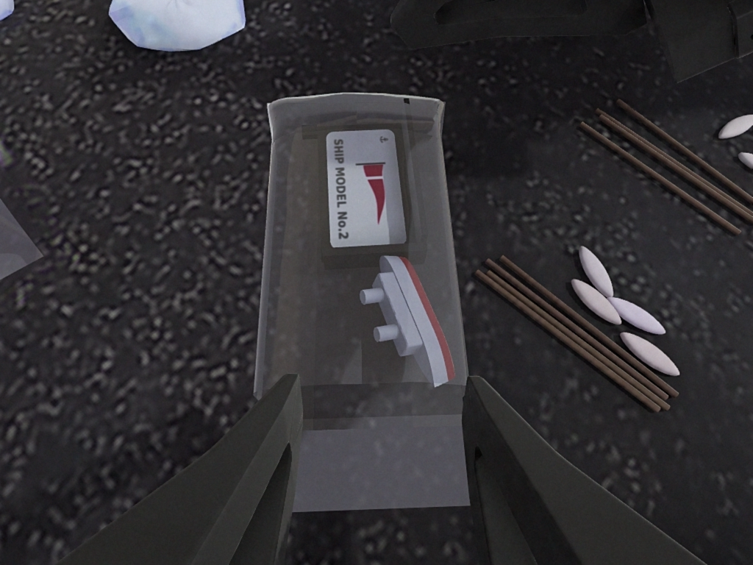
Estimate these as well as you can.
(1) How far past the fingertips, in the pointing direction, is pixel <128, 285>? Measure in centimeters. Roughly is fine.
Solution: 6 centimeters
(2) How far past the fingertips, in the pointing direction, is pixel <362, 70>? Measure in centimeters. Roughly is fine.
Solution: 14 centimeters
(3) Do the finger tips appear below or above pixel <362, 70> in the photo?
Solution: below
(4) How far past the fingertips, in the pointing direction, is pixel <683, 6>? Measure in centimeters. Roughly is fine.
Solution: 7 centimeters
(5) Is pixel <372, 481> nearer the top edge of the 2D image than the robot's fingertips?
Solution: no
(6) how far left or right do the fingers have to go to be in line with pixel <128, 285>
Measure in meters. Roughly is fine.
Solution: 0.09 meters left
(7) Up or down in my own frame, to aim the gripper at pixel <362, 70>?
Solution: up
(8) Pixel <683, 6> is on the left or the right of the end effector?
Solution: right
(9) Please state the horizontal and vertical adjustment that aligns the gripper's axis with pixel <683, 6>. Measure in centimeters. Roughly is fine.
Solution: 8 centimeters right, 8 centimeters up
